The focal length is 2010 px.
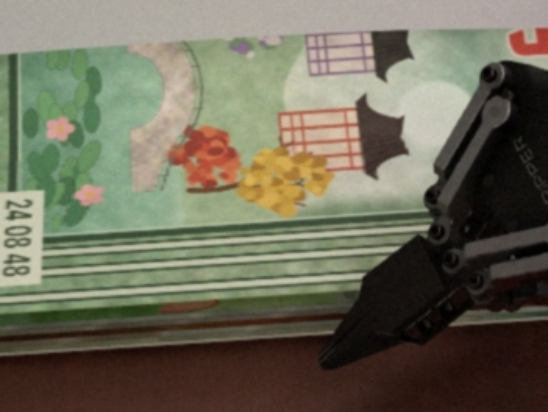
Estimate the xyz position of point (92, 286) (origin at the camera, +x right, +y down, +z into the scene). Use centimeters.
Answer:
(-6.7, 3.0, 74.2)

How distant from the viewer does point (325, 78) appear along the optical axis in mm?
810

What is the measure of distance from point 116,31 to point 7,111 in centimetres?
5.6

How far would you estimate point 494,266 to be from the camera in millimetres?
655

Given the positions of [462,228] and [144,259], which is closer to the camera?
[462,228]

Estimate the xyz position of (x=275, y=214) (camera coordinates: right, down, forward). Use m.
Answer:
(0.001, 0.003, 0.765)

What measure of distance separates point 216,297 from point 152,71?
0.121 meters

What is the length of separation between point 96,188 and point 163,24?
0.233 ft

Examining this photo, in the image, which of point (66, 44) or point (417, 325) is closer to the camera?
point (417, 325)

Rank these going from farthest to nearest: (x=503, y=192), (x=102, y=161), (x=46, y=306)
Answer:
(x=102, y=161) > (x=46, y=306) > (x=503, y=192)

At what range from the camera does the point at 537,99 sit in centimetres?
67.1

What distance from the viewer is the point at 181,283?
741 millimetres

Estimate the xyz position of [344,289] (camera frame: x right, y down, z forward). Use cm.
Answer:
(2.6, 3.1, 73.7)

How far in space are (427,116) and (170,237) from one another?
11.8 centimetres

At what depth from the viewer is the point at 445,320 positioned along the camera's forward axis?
69.2 cm

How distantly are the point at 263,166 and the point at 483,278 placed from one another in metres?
0.146

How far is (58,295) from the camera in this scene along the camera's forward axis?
0.740m

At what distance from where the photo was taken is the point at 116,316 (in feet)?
2.433

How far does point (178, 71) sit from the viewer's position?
2.670 feet

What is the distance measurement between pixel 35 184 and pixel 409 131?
5.86 inches

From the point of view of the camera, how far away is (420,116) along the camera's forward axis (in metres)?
0.798

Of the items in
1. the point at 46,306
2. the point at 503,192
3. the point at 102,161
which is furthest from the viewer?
the point at 102,161
